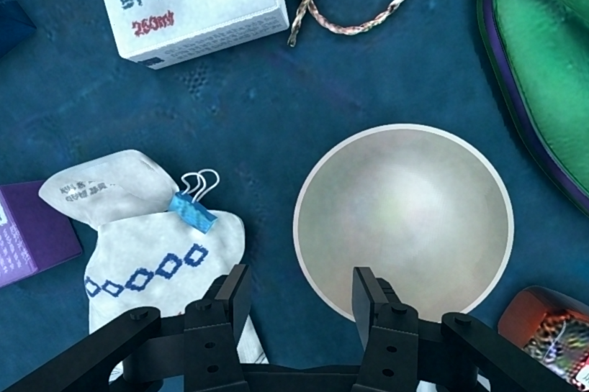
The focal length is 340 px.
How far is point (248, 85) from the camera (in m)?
0.250
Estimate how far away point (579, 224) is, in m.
0.234
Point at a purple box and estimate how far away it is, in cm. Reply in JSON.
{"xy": [2, 247], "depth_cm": 24.3}
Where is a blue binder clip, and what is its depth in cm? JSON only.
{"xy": [192, 216], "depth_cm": 22.6}
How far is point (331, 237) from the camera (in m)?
0.236
